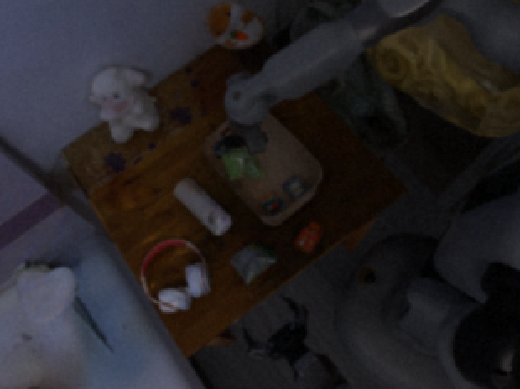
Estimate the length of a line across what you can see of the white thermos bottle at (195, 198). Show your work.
Physical size ≈ 18.6 cm
Opposite edges: (179, 182), (226, 229)
Apparent size = √((226 - 179)² + (229 - 182)²) = 66 px
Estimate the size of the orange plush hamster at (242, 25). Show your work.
Physical size ≈ 17.1 cm
Opposite edges: (208, 25), (265, 25)
Apparent size = 265 - 208 = 57 px
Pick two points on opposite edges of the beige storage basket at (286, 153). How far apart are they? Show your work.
Physical size ≈ 22.4 cm
Opposite edges: (234, 191), (291, 135)
Apparent size = √((291 - 234)² + (191 - 135)²) = 80 px
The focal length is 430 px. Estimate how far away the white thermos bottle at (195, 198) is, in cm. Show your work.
Depth = focal length · physical size / apparent size = 430 · 18.6 / 66 = 121.2 cm
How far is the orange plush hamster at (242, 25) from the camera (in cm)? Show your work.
Depth = focal length · physical size / apparent size = 430 · 17.1 / 57 = 129.0 cm
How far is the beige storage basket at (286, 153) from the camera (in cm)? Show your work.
Depth = focal length · physical size / apparent size = 430 · 22.4 / 80 = 120.4 cm
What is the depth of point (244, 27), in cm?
128.0
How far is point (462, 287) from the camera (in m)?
0.809
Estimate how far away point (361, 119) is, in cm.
140.8
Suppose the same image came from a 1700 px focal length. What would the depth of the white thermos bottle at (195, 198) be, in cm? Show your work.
Depth = focal length · physical size / apparent size = 1700 · 18.6 / 66 = 479.1 cm
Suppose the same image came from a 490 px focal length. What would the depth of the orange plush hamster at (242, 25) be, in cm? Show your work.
Depth = focal length · physical size / apparent size = 490 · 17.1 / 57 = 147.0 cm
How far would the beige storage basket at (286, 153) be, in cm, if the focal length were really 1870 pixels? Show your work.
Depth = focal length · physical size / apparent size = 1870 · 22.4 / 80 = 523.6 cm
